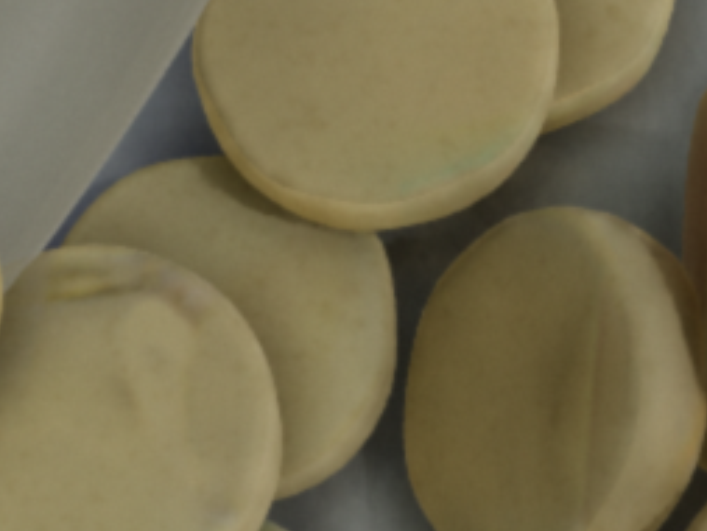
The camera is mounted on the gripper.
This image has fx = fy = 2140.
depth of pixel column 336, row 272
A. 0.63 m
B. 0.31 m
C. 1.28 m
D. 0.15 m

B. 0.31 m

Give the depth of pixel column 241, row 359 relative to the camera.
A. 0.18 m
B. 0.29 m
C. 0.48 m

B. 0.29 m

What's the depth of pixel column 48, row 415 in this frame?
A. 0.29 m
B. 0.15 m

A. 0.29 m

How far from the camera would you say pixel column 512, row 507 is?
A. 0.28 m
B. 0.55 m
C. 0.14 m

A. 0.28 m

